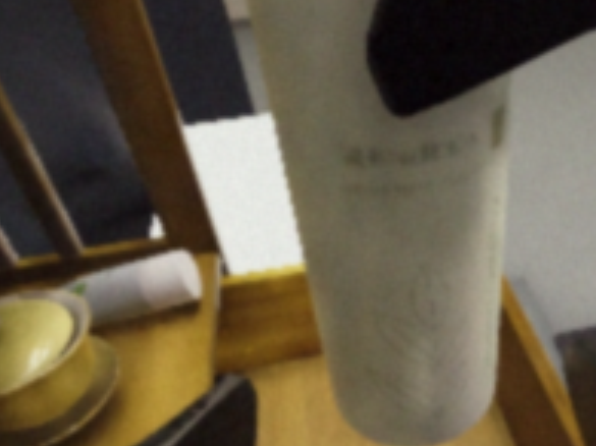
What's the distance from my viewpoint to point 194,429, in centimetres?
around 11.1 centimetres
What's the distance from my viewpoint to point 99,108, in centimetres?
around 136.5 centimetres
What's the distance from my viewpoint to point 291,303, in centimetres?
around 53.7 centimetres
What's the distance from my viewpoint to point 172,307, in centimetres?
around 47.2 centimetres
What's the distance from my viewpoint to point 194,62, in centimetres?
around 165.7 centimetres
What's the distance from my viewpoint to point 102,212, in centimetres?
around 166.1 centimetres
